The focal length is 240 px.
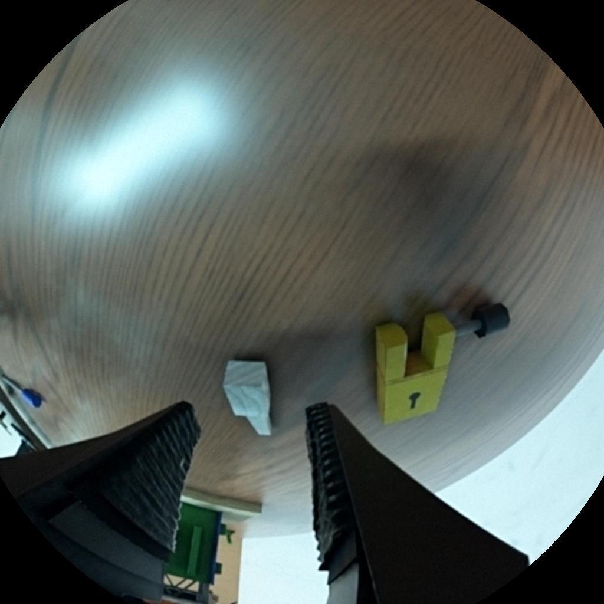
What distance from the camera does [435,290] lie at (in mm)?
86

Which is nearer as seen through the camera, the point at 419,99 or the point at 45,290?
the point at 419,99

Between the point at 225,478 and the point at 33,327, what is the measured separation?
0.715 ft

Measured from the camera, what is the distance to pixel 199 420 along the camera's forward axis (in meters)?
0.129

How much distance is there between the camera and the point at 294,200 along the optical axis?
7.0cm

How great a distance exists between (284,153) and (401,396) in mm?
106

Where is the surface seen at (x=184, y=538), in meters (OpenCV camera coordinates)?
(-0.154, 0.310, 0.176)

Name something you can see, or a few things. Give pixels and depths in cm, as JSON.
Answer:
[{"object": "block", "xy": [252, 401], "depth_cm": 9.4}, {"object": "lock", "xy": [404, 372], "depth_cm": 9.2}]

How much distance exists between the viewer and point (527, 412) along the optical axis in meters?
0.160

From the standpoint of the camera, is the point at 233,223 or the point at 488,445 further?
the point at 488,445

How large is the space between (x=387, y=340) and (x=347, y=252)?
0.036 metres

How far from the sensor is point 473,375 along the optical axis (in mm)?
115

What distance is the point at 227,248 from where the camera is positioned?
0.254 feet

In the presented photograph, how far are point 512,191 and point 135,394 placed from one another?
0.741 feet

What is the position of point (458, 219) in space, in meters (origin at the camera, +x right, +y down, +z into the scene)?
(0.057, -0.030, 0.072)

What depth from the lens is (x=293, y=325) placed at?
9.3cm

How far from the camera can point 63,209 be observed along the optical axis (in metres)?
0.063

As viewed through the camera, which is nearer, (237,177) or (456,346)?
(237,177)
